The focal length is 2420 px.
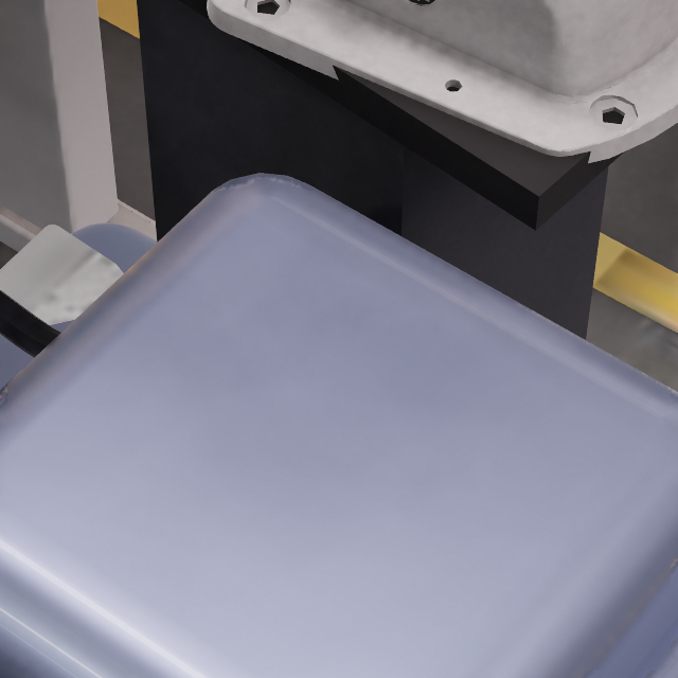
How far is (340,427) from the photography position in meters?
0.741

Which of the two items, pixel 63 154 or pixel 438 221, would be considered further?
pixel 63 154

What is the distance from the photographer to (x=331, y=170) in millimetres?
933

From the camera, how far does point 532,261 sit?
1.041 metres

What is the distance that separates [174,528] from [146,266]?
107 mm

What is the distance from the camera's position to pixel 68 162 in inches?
67.11

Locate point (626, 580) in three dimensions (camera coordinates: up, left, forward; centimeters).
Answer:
(-7.2, -8.6, 72.0)

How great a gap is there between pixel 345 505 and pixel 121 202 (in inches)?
43.59

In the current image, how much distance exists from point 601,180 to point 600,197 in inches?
0.46

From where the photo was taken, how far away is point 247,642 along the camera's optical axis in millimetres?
693

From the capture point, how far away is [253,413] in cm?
74.4

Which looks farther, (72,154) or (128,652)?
(72,154)

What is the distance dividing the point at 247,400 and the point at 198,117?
0.258 metres

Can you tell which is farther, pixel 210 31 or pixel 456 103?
pixel 210 31

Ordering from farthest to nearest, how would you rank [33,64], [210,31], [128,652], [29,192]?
1. [29,192]
2. [33,64]
3. [210,31]
4. [128,652]

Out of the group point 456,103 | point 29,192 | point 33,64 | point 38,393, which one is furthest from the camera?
point 29,192

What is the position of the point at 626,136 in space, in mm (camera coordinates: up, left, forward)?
(70, -100, 837)

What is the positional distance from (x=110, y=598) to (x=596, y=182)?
415mm

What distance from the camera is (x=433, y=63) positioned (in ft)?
2.808

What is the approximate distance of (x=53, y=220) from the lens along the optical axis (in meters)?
1.767

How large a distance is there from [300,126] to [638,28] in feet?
0.501

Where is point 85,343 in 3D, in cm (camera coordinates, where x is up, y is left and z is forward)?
(-0.2, 8.0, 76.3)

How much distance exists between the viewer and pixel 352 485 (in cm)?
72.7
